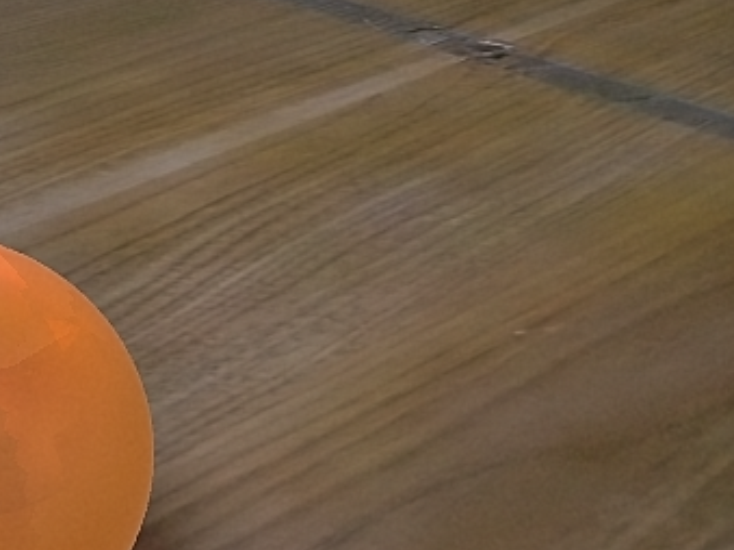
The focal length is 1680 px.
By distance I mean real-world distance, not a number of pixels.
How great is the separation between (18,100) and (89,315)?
10.62 inches

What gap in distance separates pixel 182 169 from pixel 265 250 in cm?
5.7

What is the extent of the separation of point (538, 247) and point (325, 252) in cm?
5.8

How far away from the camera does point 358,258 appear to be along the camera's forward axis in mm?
446

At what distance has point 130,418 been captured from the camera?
27.5cm

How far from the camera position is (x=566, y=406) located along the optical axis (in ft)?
1.256

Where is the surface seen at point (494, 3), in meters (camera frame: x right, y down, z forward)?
(0.049, -0.104, 0.652)

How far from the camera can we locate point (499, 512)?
13.51 inches

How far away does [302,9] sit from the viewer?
63.1 centimetres

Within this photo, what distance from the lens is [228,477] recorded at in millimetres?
350

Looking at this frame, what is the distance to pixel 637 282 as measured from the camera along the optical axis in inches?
17.39

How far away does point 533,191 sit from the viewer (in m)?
0.492

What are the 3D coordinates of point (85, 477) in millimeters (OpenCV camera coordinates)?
(-44, 32, 262)

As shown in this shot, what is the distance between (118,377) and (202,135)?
24.9 centimetres

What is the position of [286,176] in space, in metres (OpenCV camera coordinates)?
(-0.023, -0.029, 0.492)

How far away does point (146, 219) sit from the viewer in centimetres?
46.0

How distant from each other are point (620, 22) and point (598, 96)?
8.3 centimetres

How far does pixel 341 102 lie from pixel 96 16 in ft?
0.378
